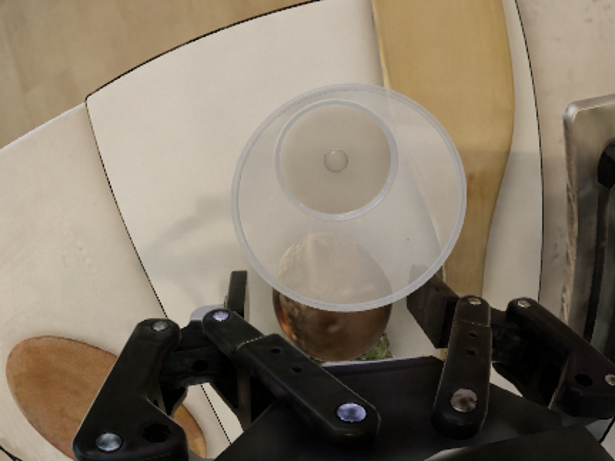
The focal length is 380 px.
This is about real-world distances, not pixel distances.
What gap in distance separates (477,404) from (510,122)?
0.428ft

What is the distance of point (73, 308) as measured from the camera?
21.3cm

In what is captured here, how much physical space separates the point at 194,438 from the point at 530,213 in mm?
270

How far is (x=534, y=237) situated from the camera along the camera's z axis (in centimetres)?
18.3

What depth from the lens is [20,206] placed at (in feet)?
0.61

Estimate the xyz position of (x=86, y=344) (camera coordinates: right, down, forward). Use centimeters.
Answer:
(-14.8, 7.9, 22.1)

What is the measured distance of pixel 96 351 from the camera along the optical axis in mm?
221

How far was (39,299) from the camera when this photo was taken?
0.694 feet

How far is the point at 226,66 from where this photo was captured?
0.498ft

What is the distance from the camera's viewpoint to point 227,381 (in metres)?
0.12

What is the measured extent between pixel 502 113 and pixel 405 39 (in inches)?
2.15

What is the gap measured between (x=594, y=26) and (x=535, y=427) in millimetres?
201

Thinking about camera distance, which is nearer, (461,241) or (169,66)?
(169,66)

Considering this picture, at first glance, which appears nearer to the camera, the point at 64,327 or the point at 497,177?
the point at 497,177

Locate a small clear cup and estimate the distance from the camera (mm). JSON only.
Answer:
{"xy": [321, 203], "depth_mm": 175}

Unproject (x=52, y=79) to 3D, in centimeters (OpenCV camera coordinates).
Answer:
(-83.3, -51.2, 99.8)

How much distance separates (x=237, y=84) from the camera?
0.509ft

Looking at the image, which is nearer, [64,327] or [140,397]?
[140,397]
